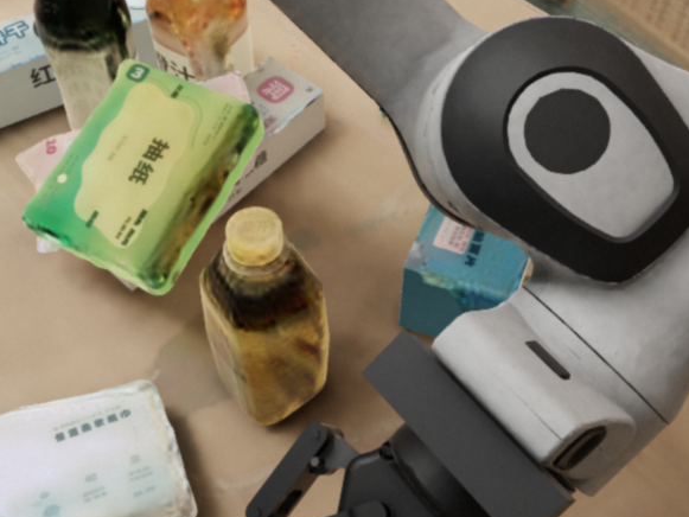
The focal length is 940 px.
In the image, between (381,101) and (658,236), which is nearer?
(658,236)

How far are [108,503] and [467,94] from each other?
318mm

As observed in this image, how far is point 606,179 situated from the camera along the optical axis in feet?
1.186

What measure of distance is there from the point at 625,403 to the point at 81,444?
32.4cm

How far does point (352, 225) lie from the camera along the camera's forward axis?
701 mm

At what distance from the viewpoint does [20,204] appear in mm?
712

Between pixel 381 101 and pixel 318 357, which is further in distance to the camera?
pixel 318 357

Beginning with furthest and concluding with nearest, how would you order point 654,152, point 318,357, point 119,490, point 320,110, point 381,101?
1. point 320,110
2. point 318,357
3. point 119,490
4. point 381,101
5. point 654,152

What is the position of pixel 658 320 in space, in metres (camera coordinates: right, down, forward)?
(0.127, 0.025, 0.383)

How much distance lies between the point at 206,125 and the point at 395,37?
18.2 centimetres

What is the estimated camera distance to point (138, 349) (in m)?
0.640

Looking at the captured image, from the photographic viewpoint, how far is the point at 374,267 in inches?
26.76

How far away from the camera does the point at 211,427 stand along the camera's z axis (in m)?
0.606

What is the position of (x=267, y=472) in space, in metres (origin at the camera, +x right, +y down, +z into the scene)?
(-0.049, 0.135, 0.589)

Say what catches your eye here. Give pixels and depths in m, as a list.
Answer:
- green tissue pack (144,235): 0.587 m
- bottle (244,310): 0.503 m

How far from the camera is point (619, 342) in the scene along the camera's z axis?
383 mm

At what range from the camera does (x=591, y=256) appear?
371mm

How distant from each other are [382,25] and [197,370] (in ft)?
0.898
